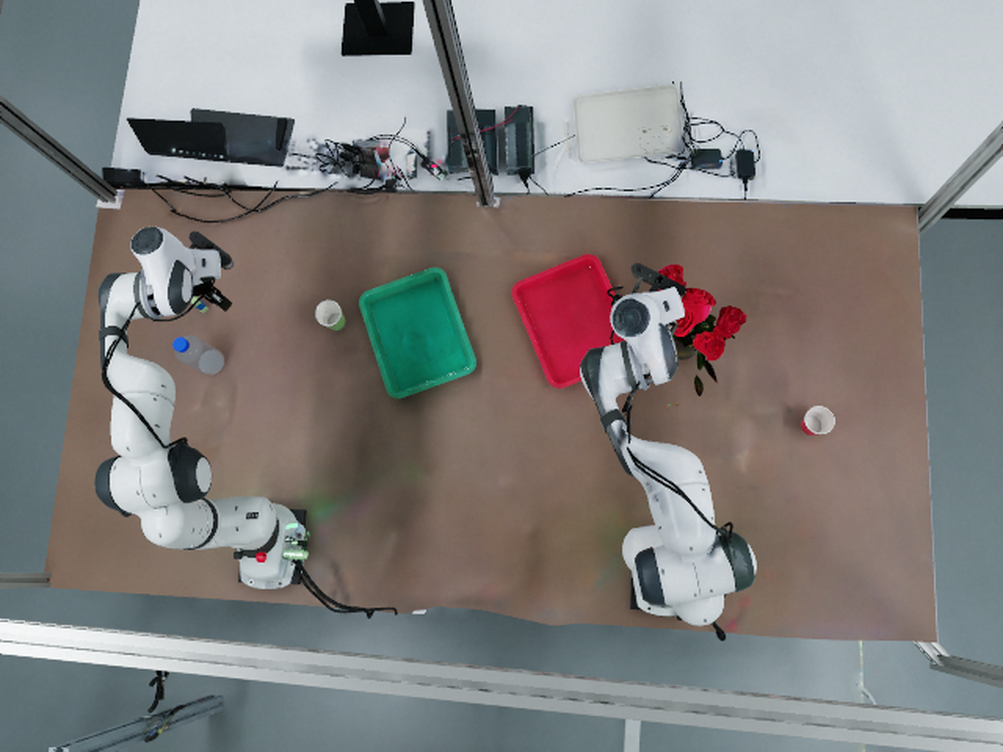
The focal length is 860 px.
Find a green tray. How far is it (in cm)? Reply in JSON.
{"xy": [417, 362], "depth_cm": 240.2}
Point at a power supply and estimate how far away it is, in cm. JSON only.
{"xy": [524, 157], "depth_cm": 246.9}
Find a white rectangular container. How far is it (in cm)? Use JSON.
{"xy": [604, 116], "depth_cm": 252.1}
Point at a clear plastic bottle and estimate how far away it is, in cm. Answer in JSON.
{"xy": [199, 362], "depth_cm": 232.6}
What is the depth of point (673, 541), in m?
1.48
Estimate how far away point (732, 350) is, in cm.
233.2
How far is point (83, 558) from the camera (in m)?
2.37
